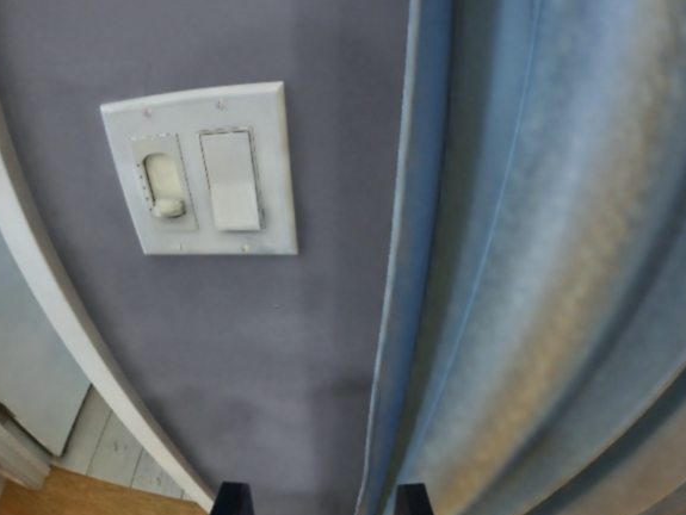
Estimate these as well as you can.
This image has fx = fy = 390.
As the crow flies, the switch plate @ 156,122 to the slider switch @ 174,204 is 5.4 centimeters.
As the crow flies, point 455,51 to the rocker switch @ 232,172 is 13.8 centimeters.
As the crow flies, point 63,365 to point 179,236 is 140.2 centimeters.
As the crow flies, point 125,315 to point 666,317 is 37.2 centimeters.
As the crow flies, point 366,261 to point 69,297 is 25.6 centimeters.
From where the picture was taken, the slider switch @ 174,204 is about 22.9 centimeters away.
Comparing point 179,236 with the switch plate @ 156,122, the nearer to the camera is the switch plate @ 156,122.
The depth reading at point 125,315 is 30.5 centimeters.
